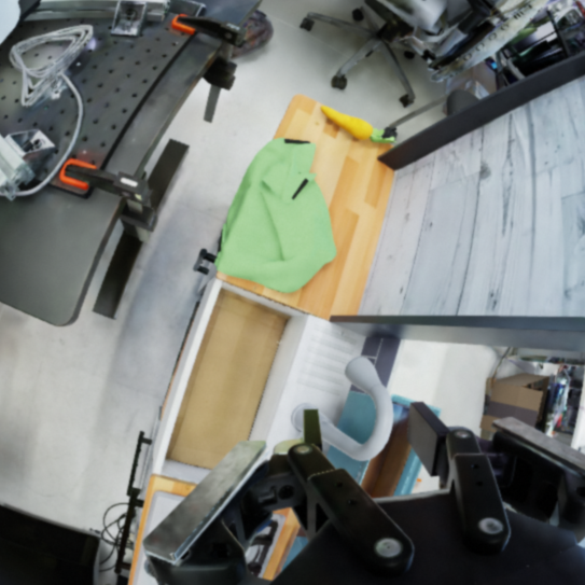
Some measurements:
To get my fingers lined up with the grey faucet at pixel [365, 380], which way and how far do I move sideways?
A: right by 50 millimeters
B: left by 50 millimeters
A

I want to know the distance between the gripper fingertips and the green cloth at pixel [282, 242].
A: 404 millimeters
B: 2268 millimeters
C: 1276 millimeters
D: 718 millimeters
A

Say whether pixel [75, 220] is left of the gripper.
A: No
B: Yes
B

